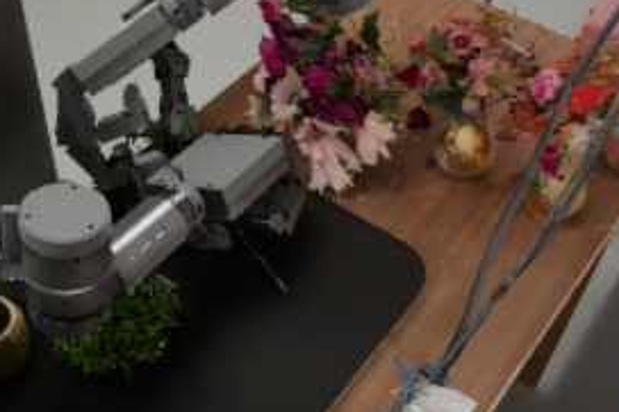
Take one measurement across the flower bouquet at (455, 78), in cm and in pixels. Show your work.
True span ≈ 10.8 cm
Edges: (421, 99), (509, 46)
Span in the image = √((509 − 421)² + (99 − 46)²) = 103 px
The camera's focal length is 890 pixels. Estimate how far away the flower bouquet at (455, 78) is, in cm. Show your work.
Distance from the camera = focal length × true span / span in the image = 890 × 10.8 / 103 = 93.3 cm
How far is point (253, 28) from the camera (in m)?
2.473
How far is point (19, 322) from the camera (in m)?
0.835
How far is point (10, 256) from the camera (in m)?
0.668
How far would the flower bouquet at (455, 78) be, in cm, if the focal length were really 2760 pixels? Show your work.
Distance from the camera = focal length × true span / span in the image = 2760 × 10.8 / 103 = 289.4 cm
